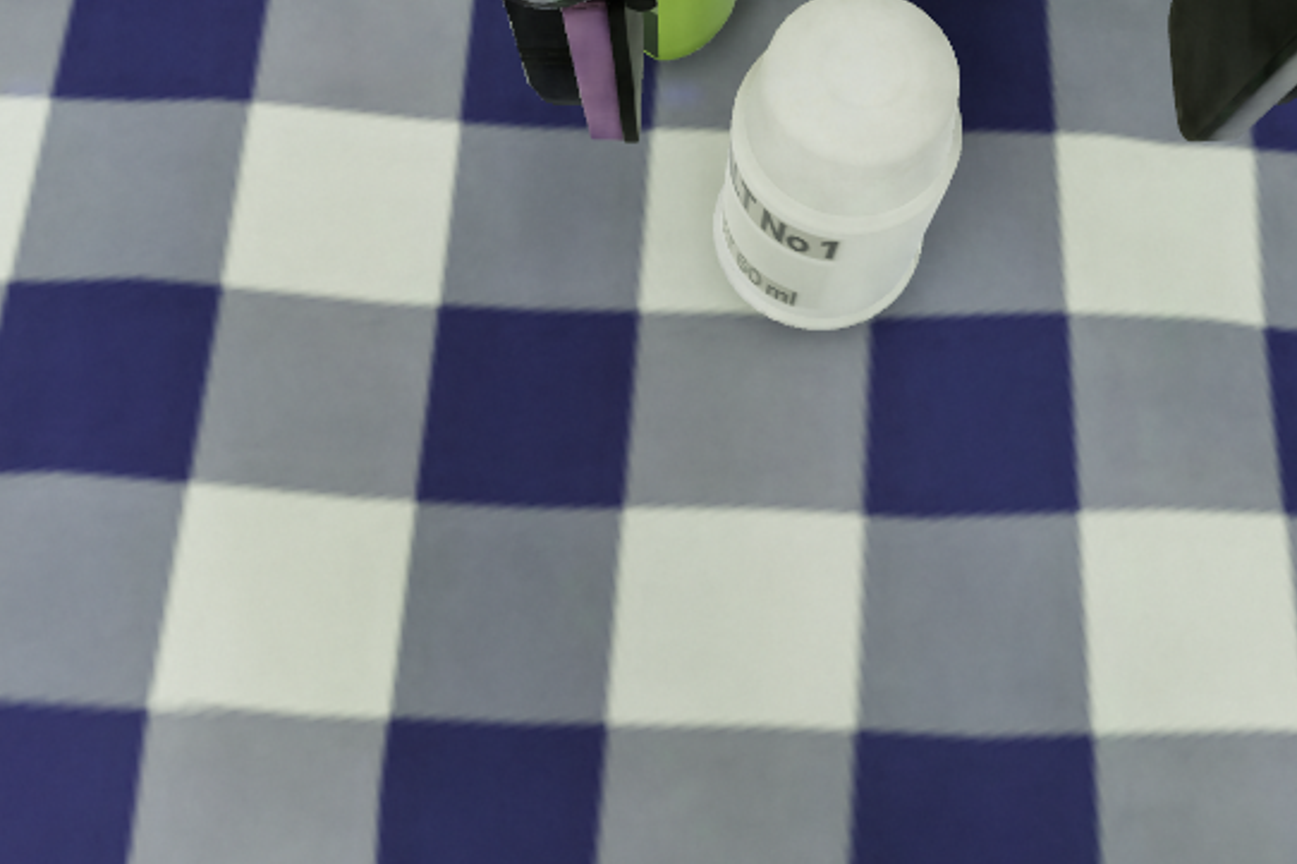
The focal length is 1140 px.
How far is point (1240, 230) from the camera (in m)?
0.247
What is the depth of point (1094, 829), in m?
0.213
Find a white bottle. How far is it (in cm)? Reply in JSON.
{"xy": [841, 190], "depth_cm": 18.1}
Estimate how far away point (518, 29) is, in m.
0.131
